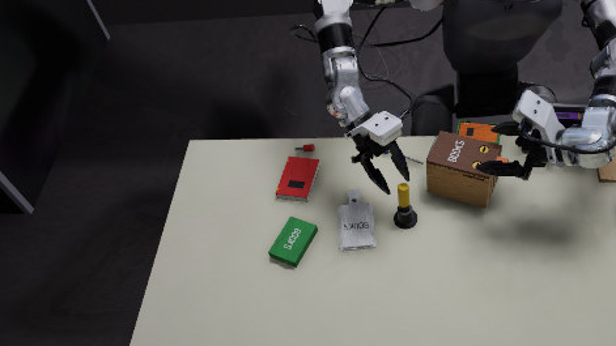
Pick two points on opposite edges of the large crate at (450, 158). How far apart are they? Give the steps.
Physical span ≈ 11.8 cm
Edge pixels: (456, 199), (473, 138)
Span in pixels = √((473 − 456)² + (199 − 138)²) = 63 px
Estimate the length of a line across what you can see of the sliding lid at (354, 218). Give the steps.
Physical span ≈ 6.6 cm
Edge pixels: (338, 220), (374, 217)
Span in pixels = √((374 − 338)² + (220 − 217)²) = 36 px
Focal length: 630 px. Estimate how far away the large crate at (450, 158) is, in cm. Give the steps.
Depth = focal length × physical span / span in pixels = 630 × 11.8 / 63 = 118.0 cm
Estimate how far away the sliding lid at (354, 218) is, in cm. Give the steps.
Depth = focal length × physical span / span in pixels = 630 × 6.6 / 36 = 115.5 cm
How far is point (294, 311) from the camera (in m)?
1.113
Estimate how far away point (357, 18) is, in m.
2.736
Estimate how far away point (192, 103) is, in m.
2.603
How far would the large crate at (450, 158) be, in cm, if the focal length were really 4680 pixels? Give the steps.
Depth = focal length × physical span / span in pixels = 4680 × 11.8 / 63 = 876.6 cm
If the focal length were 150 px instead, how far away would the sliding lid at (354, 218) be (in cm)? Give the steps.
Depth = focal length × physical span / span in pixels = 150 × 6.6 / 36 = 27.5 cm
